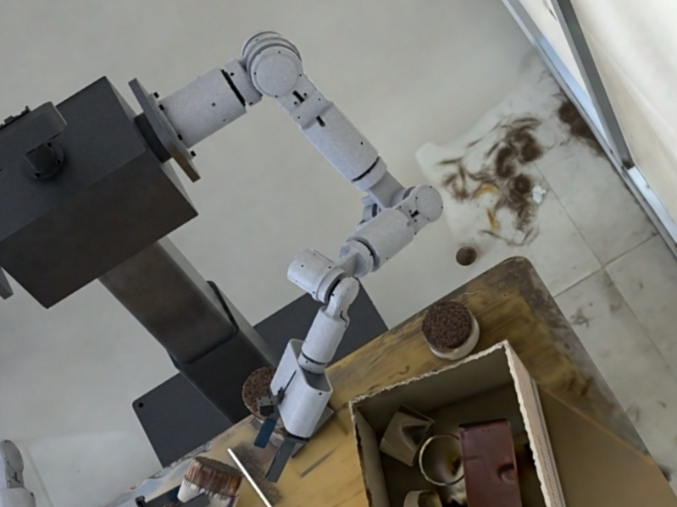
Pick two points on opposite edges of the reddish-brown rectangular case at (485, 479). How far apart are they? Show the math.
Physical size ≈ 9.1 cm
Opposite edges: (464, 482), (517, 475)
Apparent size = √((517 − 464)² + (482 − 475)²) = 53 px
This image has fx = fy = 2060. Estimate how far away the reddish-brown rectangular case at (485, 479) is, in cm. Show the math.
Distance = focal length × physical size ÷ apparent size = 2060 × 9.1 ÷ 53 = 353.7 cm
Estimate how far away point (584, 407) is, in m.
3.604
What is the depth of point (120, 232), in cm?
341.4
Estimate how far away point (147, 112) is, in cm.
334.5
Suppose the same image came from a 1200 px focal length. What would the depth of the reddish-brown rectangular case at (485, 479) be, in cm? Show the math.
Distance = focal length × physical size ÷ apparent size = 1200 × 9.1 ÷ 53 = 206.0 cm
